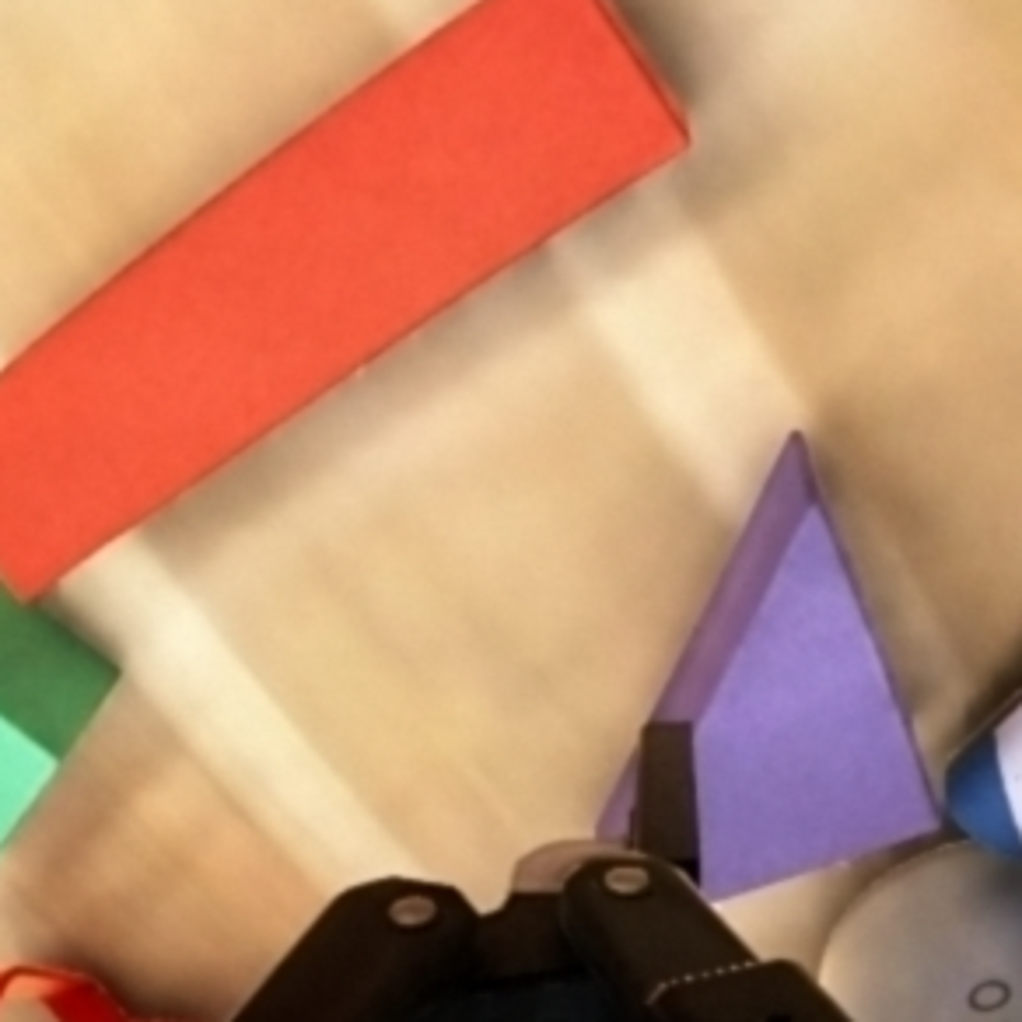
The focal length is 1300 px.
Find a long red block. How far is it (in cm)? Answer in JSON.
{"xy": [316, 239], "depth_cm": 19.8}
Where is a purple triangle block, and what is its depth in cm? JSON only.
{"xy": [838, 719], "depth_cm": 23.1}
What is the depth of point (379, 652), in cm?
27.2
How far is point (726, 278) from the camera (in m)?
0.239
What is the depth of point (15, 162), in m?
0.230
